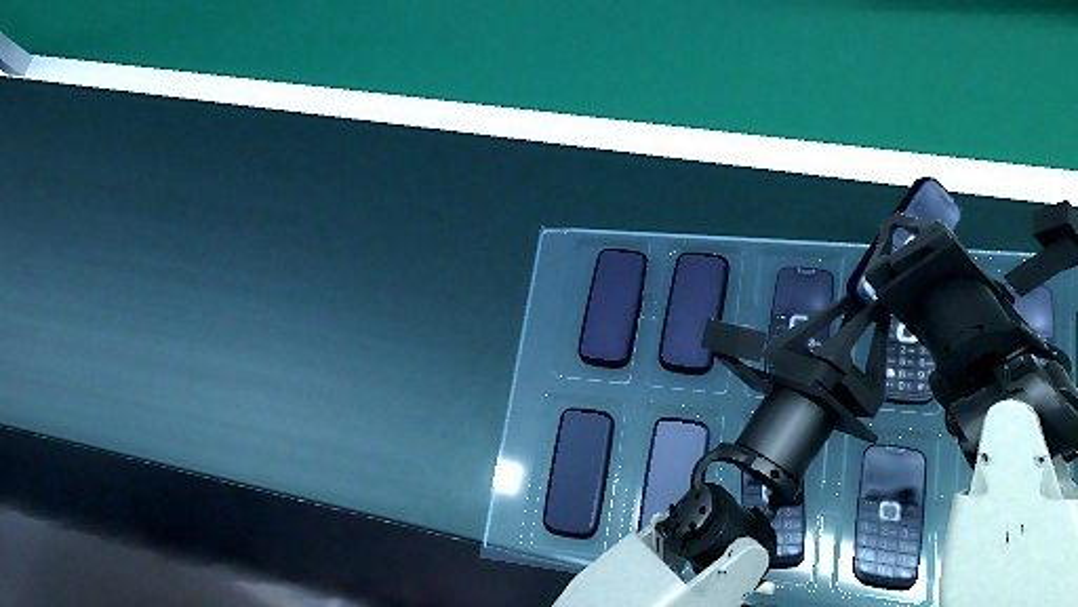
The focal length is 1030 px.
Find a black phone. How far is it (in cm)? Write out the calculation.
Location: (883, 471)
Endpoints: (883, 590), (896, 444)
Apparent size = √((896 - 883)² + (590 - 444)²) = 147 px
Actual size ≈ 12.2 cm
Distance from the camera = focal length × actual size / apparent size = 1030 × 12.2 / 147 = 85.5 cm
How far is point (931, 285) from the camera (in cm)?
72.7
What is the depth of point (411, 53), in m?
1.194
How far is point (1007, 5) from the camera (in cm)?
101.2
